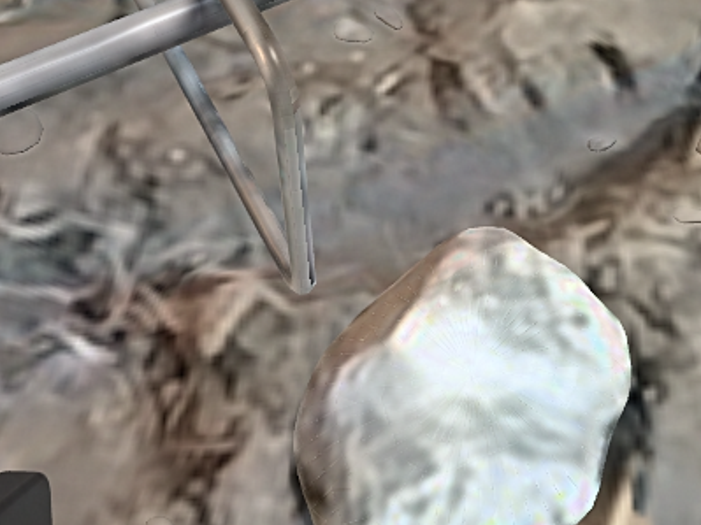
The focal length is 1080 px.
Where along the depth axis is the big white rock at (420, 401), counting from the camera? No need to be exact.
I'd say 0.36m.
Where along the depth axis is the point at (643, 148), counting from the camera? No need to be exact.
I'd say 0.47m.
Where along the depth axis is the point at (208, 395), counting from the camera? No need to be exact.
I'd say 0.40m.
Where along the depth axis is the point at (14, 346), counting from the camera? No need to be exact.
I'd say 0.42m.
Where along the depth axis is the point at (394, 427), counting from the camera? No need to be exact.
I'd say 0.36m.
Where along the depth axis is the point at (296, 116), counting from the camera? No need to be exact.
I'd say 0.20m.
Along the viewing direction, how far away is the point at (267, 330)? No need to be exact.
It's roughly 0.40m from the lens.
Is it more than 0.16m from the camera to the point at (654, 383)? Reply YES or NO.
YES
